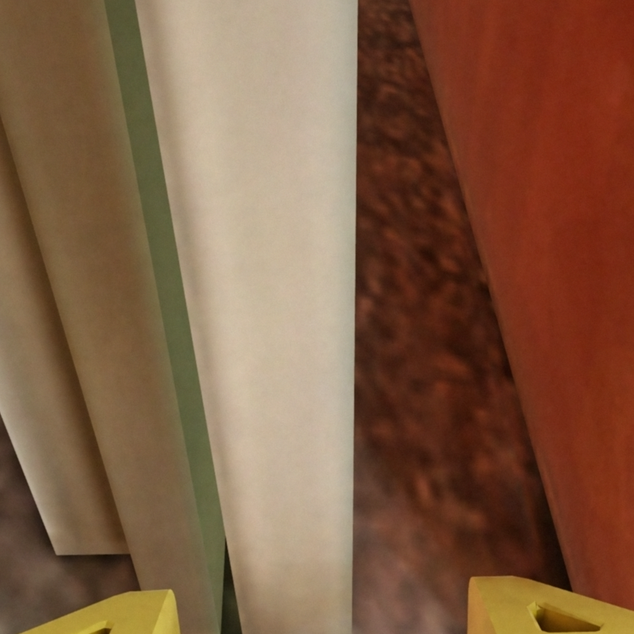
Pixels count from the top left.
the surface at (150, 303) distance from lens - 8 cm
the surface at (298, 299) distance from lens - 7 cm
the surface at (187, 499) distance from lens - 11 cm
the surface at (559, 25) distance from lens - 13 cm
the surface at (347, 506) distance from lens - 9 cm
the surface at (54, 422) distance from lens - 11 cm
